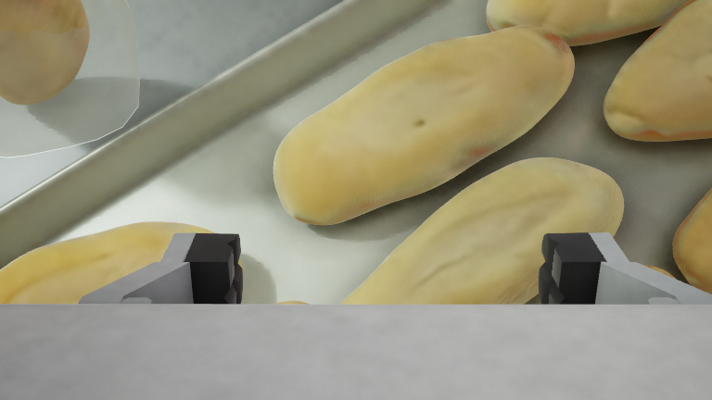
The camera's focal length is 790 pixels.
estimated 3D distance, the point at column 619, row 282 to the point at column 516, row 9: 24.9 centimetres
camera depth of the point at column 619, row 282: 16.2 centimetres
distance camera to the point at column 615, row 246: 17.2 centimetres
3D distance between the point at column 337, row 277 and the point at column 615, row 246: 21.5 centimetres
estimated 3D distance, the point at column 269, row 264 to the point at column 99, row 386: 27.1 centimetres
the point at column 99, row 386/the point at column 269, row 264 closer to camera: the point at column 99, row 386
